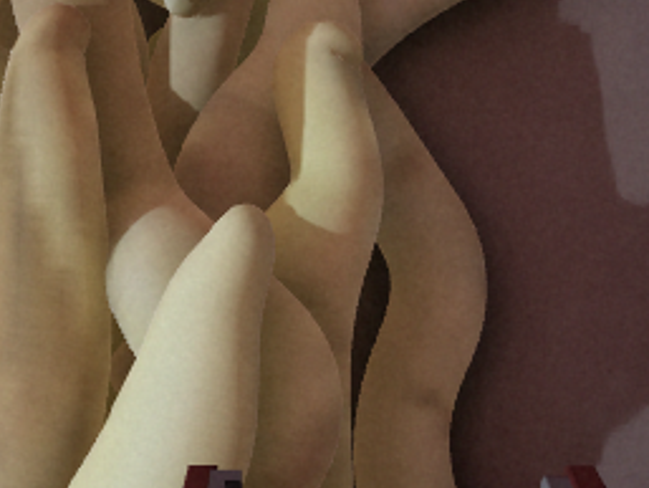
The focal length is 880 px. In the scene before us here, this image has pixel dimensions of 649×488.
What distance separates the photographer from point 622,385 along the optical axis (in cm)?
22.0

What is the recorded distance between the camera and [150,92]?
0.721 ft

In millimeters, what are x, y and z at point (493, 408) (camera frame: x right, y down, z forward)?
(42, 42, 221)

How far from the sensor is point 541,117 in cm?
24.7

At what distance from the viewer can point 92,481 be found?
0.143m

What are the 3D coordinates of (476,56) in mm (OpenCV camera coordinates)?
(42, -52, 255)

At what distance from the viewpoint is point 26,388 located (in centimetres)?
16.3

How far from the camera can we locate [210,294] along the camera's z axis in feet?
0.467

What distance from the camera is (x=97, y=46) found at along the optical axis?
0.579ft

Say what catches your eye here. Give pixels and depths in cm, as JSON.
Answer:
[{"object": "long curved strip", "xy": [397, 451], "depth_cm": 20.4}]

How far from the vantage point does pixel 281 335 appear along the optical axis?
155 millimetres
